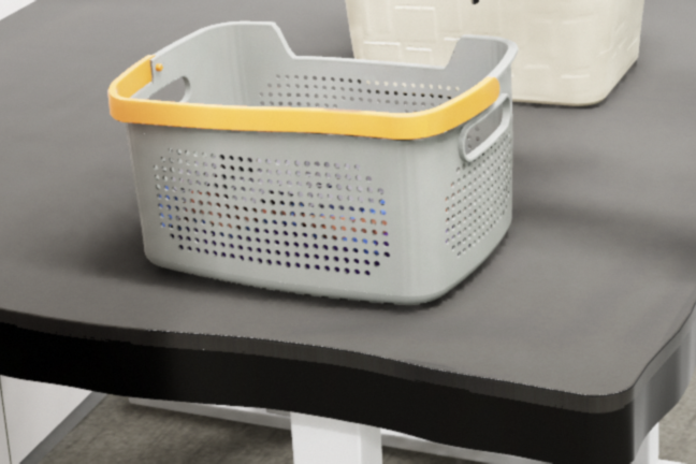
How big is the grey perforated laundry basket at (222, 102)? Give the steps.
Actual span ≈ 37.9 cm
Edge pixels: (128, 150), (512, 174)
Span in pixels = √((512 − 128)² + (174 − 150)²) = 385 px
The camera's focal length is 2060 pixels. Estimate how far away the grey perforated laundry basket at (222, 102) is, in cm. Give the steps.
Distance = focal length × actual span ÷ span in pixels = 2060 × 37.9 ÷ 385 = 202.8 cm
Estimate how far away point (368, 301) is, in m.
1.975
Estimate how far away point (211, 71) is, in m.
2.210
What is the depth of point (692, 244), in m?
2.070
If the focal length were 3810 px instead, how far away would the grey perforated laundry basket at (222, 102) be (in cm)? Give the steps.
Distance = focal length × actual span ÷ span in pixels = 3810 × 37.9 ÷ 385 = 375.1 cm
